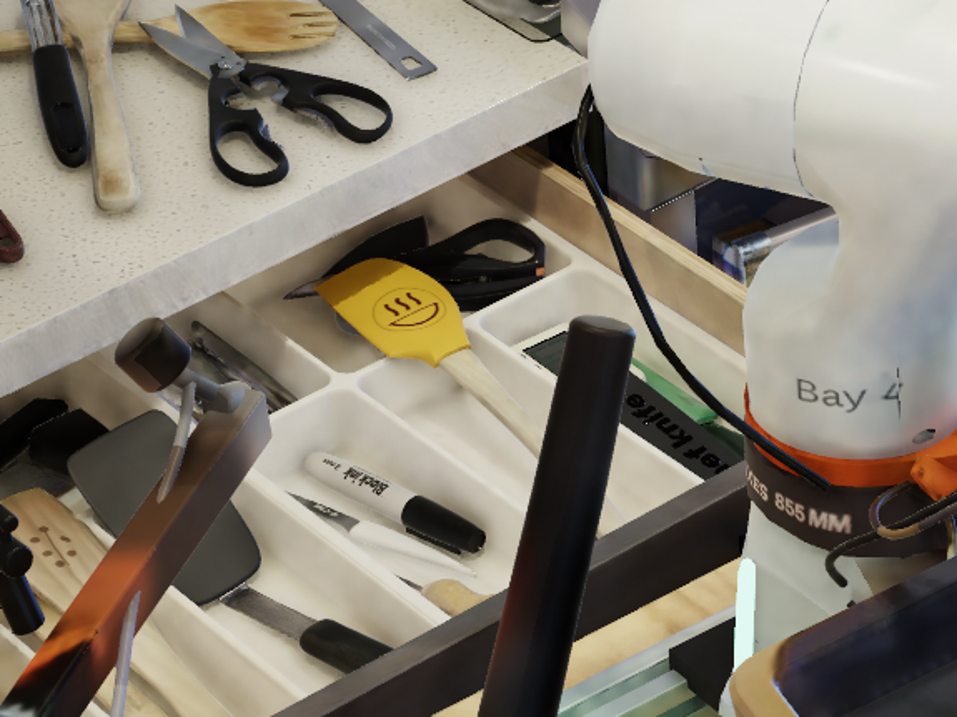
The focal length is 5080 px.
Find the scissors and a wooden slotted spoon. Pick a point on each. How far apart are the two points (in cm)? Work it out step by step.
Scissors: at (220, 123), depth: about 303.5 cm
Wooden slotted spoon: at (280, 22), depth: about 314.9 cm
Difference in the image plane: about 7.4 cm
Depth difference = 314.9 - 303.5 = 11.4 cm
Total distance = sqrt(difference in the image plane^2 + depth difference^2) = sqrt(7.4^2 + 11.4^2) = 13.6 cm
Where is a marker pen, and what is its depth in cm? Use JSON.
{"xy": [348, 474], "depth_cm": 299.4}
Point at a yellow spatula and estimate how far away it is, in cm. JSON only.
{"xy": [405, 305], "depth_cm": 306.3}
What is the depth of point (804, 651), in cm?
231.2
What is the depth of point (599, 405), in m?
2.026
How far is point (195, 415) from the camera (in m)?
3.053
